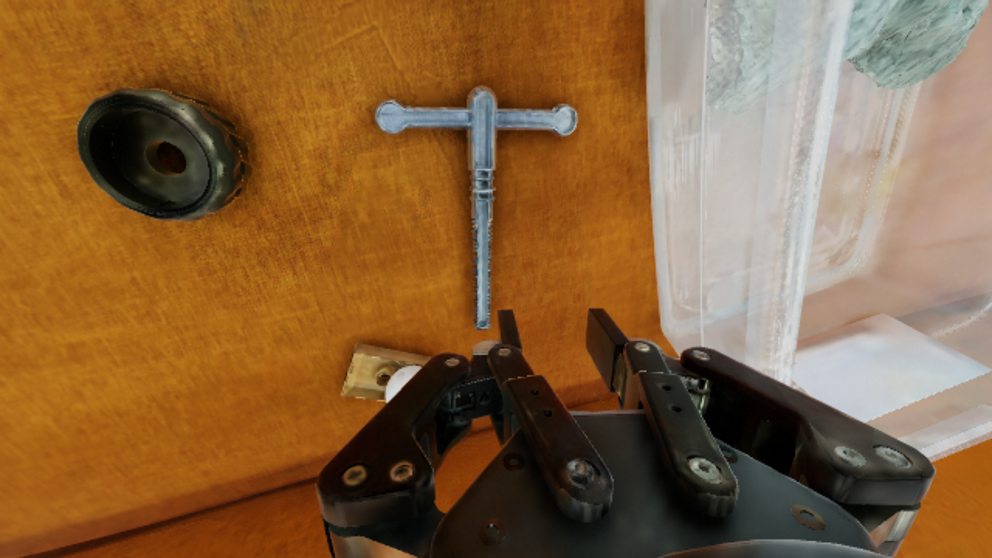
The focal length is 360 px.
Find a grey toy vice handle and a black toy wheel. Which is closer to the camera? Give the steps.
Grey toy vice handle: at (389, 112), depth ≈ 19.4 cm
Black toy wheel: at (127, 161), depth ≈ 16.4 cm
Depths: 16.4 < 19.4
Closer: black toy wheel
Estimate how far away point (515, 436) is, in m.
0.09
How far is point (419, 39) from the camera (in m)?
0.19
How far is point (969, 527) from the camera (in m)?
0.24
